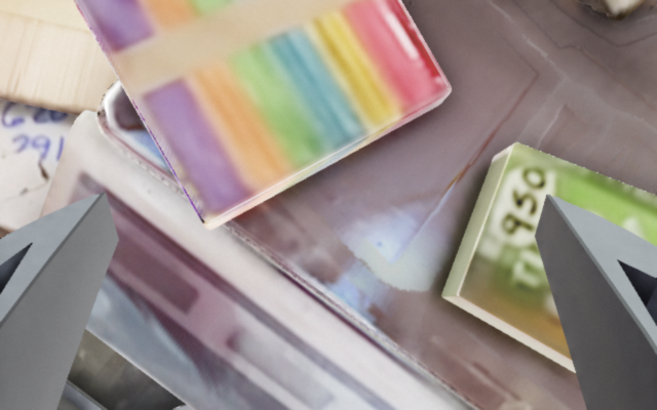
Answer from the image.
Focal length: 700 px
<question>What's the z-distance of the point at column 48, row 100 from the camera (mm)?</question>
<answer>around 368 mm</answer>
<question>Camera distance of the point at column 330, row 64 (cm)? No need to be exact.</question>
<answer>around 26 cm</answer>
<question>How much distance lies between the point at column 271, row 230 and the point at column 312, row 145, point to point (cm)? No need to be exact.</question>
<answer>around 4 cm</answer>
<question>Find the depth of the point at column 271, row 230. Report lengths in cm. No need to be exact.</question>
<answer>around 27 cm</answer>
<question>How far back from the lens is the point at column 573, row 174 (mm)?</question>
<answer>around 258 mm</answer>
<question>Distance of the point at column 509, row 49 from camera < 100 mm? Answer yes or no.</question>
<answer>no</answer>
